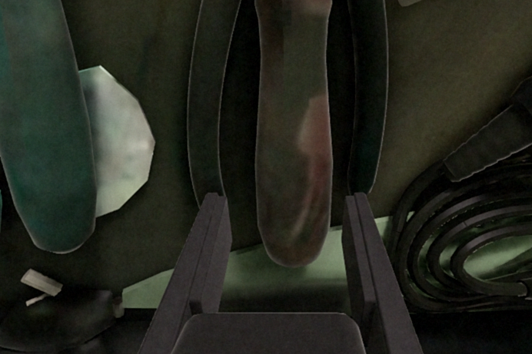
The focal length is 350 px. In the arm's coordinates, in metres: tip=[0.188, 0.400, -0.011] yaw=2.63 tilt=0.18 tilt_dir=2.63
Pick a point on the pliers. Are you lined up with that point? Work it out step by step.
Pliers: pixel (221, 1)
Going straight down, the gripper lands at: (284, 209)
Error right in the image ≈ -0.016 m
Error up in the image ≈ 0.073 m
Image right, in the arm's axes = (cos(yaw), sin(yaw)) = (cos(2.63), sin(2.63)) = (-0.872, 0.490)
Image up, in the arm's axes = (-sin(yaw), cos(yaw)) = (-0.490, -0.872)
Move = error right · image right + error up · image up = -0.016 · (-0.872, 0.490) + 0.073 · (-0.490, -0.872) = (-0.022, -0.071) m
Goal = tip + move = (0.188, 0.400) + (-0.022, -0.071) = (0.166, 0.329) m
Distance to move = √((-0.022)² + (-0.071)²) = 0.074 m
Lined up (within 0.02 m)? 0.074 ≥ 0.02, so no
